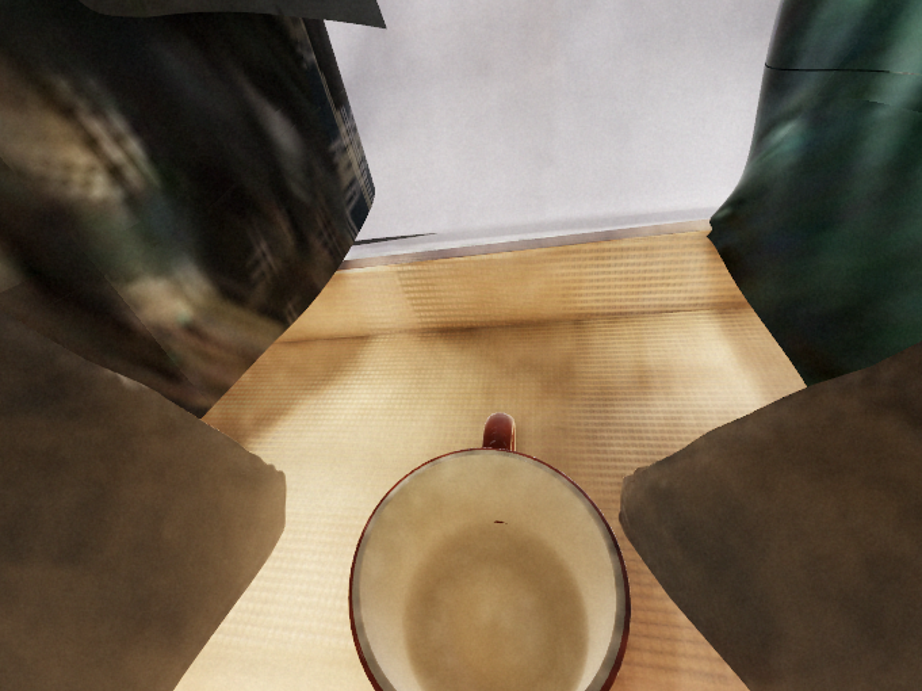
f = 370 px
- distance left right from fingers to the spot at pixel (x=808, y=336), in centimeters? A rough figure will do.
- 12 centimetres right
- The distance from the gripper fingertips to the small cup is what, in centimeters? A rough figure will do.
- 7 centimetres
- Which direction along each gripper axis, and how far, to get the fingertips on the spot at pixel (x=456, y=44), in centimeters? A rough figure will do.
- 1 centimetre right, 21 centimetres up, 25 centimetres forward
